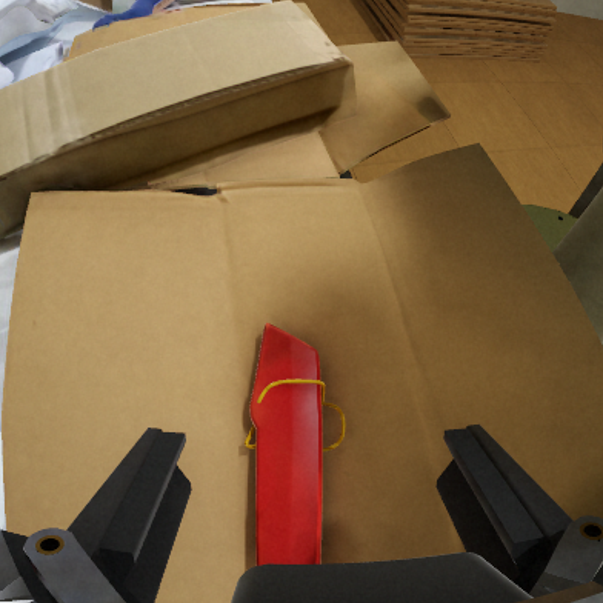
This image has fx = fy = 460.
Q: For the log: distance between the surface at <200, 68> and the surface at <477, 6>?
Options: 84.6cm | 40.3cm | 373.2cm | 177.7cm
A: 177.7cm
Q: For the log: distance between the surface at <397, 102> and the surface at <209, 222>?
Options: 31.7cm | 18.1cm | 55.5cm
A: 18.1cm
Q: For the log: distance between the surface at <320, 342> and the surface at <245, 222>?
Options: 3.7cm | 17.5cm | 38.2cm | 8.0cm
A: 8.0cm
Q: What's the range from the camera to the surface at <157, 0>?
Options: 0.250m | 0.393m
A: 0.393m
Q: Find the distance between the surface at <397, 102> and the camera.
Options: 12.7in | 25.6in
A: 12.7in
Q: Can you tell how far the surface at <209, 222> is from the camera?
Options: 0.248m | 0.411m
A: 0.248m
